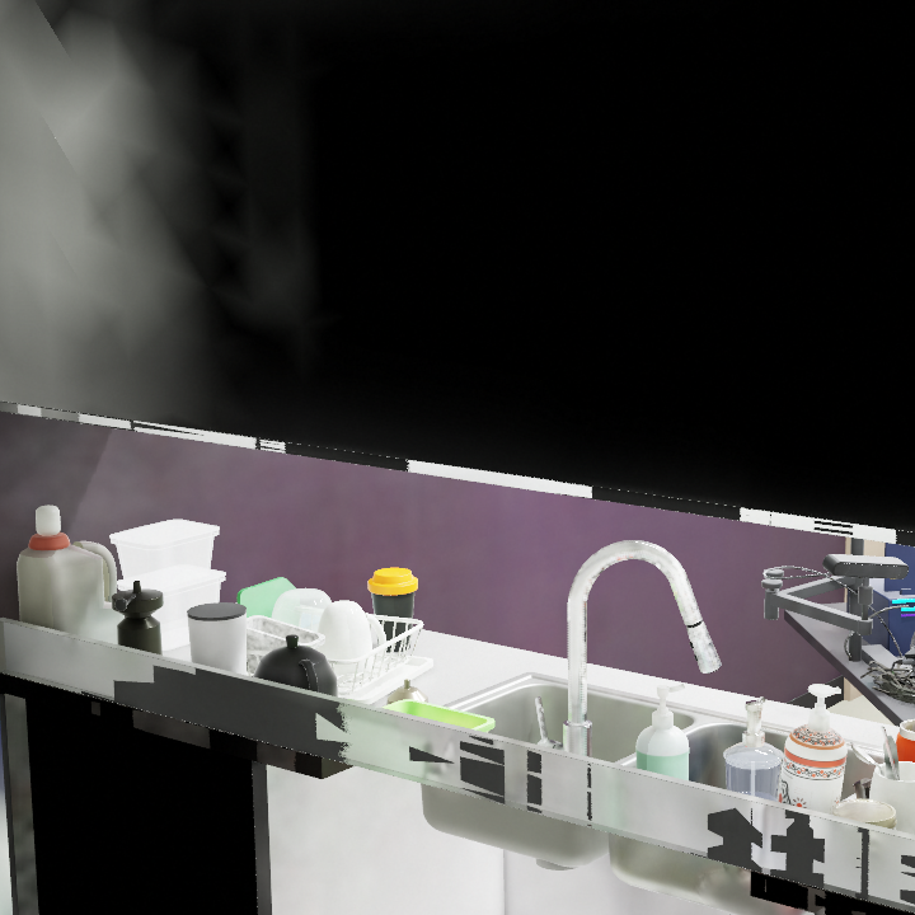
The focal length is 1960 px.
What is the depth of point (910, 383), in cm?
247.5
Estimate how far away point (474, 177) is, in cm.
282.2
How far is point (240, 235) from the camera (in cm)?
311.0
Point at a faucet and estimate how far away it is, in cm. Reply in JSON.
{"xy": [693, 620], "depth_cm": 305.2}
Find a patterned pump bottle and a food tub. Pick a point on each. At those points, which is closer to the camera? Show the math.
Patterned pump bottle: pixel (802, 768), depth ≈ 270.8 cm
Food tub: pixel (145, 550), depth ≈ 373.0 cm
Compare the depths: 270.8 < 373.0
Closer to the camera: patterned pump bottle
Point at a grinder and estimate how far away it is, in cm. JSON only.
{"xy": [135, 632], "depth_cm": 355.0}
